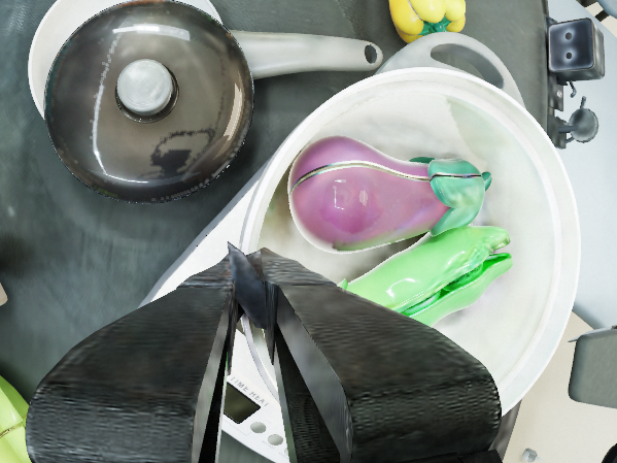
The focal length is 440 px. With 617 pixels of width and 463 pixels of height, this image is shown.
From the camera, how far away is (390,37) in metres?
0.28

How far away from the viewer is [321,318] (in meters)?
0.07

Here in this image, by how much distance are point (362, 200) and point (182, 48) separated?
0.452ft

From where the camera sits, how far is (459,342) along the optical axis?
17.4 cm

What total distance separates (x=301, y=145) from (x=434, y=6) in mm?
184

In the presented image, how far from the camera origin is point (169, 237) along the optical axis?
25.2 centimetres

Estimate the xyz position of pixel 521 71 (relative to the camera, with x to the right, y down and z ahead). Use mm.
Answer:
(180, -126, 317)

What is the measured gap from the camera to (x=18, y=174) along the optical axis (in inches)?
8.81

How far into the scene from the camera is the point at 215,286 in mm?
91

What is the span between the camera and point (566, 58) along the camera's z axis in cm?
29.8

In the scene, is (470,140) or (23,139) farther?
(23,139)

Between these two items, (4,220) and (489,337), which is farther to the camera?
(4,220)

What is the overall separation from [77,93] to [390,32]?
0.21 metres

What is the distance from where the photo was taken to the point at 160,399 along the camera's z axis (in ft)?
0.14

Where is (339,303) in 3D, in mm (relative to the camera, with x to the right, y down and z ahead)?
(6, 13, 78)

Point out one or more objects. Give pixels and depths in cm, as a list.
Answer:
- purple eggplant (343, 213): 13.0 cm
- dark pan lid (130, 96): 18.6 cm

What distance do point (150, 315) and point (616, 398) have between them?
608 millimetres

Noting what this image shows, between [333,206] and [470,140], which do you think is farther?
[470,140]
